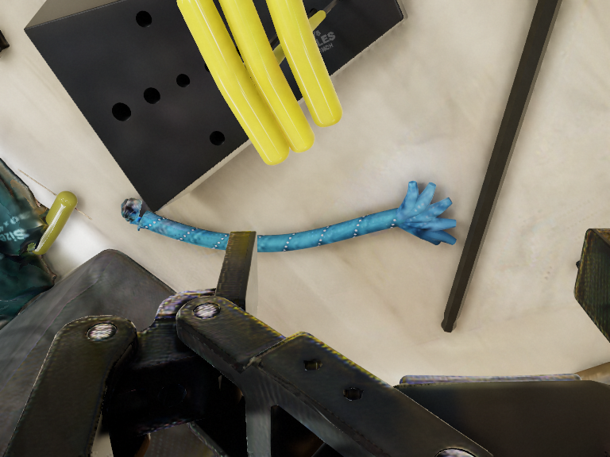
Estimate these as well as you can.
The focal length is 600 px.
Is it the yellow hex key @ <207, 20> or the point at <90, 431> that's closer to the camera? point at <90, 431>
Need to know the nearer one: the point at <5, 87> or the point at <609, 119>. point at <609, 119>
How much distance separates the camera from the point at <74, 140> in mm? 437
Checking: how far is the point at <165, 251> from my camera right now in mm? 477
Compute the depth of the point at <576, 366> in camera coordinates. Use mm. 447
